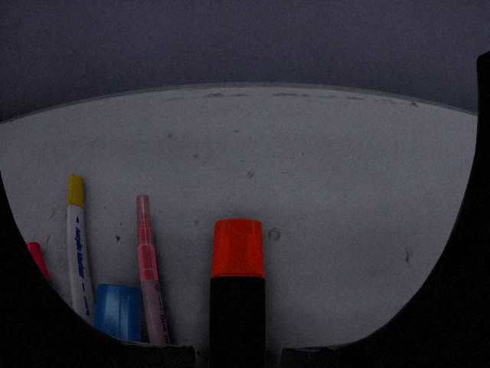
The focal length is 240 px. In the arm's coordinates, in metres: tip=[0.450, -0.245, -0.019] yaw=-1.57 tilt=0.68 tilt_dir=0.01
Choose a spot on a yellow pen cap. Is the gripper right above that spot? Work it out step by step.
Yellow pen cap: pixel (75, 195)
Spot straight below the gripper: (237, 345)
Offset right in the picture ~ -0.120 m
Offset up in the picture ~ 0.083 m
Picture right, in the arm's axes = (cos(yaw), sin(yaw)) = (cos(-1.57), sin(-1.57)) = (0.001, -1.000)
Picture up, in the arm's axes = (-sin(yaw), cos(yaw)) = (1.000, 0.001)
Move = offset right * picture right + offset up * picture up = -0.120 * (0.001, -1.000) + 0.083 * (1.000, 0.001) = (0.083, 0.120) m
Target = tip + move = (0.450, -0.245) + (0.083, 0.120) = (0.533, -0.125) m
Length of the move = sqrt(0.083**2 + 0.120**2) = 0.146 m
Lined up (within 0.02 m)? 0.146 >= 0.02, so no
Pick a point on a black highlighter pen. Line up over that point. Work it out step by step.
Black highlighter pen: pixel (235, 306)
Spot straight below the gripper: (237, 345)
Offset right in the picture ~ -0.001 m
Offset up in the picture ~ 0.019 m
Picture right, in the arm's axes = (cos(yaw), sin(yaw)) = (cos(-1.57), sin(-1.57)) = (0.001, -1.000)
Picture up, in the arm's axes = (-sin(yaw), cos(yaw)) = (1.000, 0.001)
Move = offset right * picture right + offset up * picture up = -0.001 * (0.001, -1.000) + 0.019 * (1.000, 0.001) = (0.019, 0.001) m
Target = tip + move = (0.450, -0.245) + (0.019, 0.001) = (0.469, -0.244) m
Length of the move = sqrt(0.019**2 + 0.001**2) = 0.019 m
Lined up before the move (within 0.02 m)? 0.019 < 0.02, so yes
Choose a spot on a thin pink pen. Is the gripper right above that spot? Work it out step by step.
Thin pink pen: pixel (152, 299)
Spot straight below the gripper: (237, 345)
Offset right in the picture ~ -0.044 m
Offset up in the picture ~ 0.020 m
Picture right, in the arm's axes = (cos(yaw), sin(yaw)) = (cos(-1.57), sin(-1.57)) = (0.001, -1.000)
Picture up, in the arm's axes = (-sin(yaw), cos(yaw)) = (1.000, 0.001)
Move = offset right * picture right + offset up * picture up = -0.044 * (0.001, -1.000) + 0.020 * (1.000, 0.001) = (0.020, 0.044) m
Target = tip + move = (0.450, -0.245) + (0.020, 0.044) = (0.470, -0.201) m
Length of the move = sqrt(0.020**2 + 0.044**2) = 0.048 m
Lined up (within 0.02 m)? 0.048 >= 0.02, so no
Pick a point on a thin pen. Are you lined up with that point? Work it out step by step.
Thin pen: pixel (84, 290)
Spot straight below the gripper: (237, 345)
Offset right in the picture ~ -0.089 m
Offset up in the picture ~ 0.018 m
Picture right, in the arm's axes = (cos(yaw), sin(yaw)) = (cos(-1.57), sin(-1.57)) = (0.001, -1.000)
Picture up, in the arm's axes = (-sin(yaw), cos(yaw)) = (1.000, 0.001)
Move = offset right * picture right + offset up * picture up = -0.089 * (0.001, -1.000) + 0.018 * (1.000, 0.001) = (0.018, 0.089) m
Target = tip + move = (0.450, -0.245) + (0.018, 0.089) = (0.468, -0.156) m
Length of the move = sqrt(0.018**2 + 0.089**2) = 0.091 m
Lined up (within 0.02 m)? 0.091 >= 0.02, so no
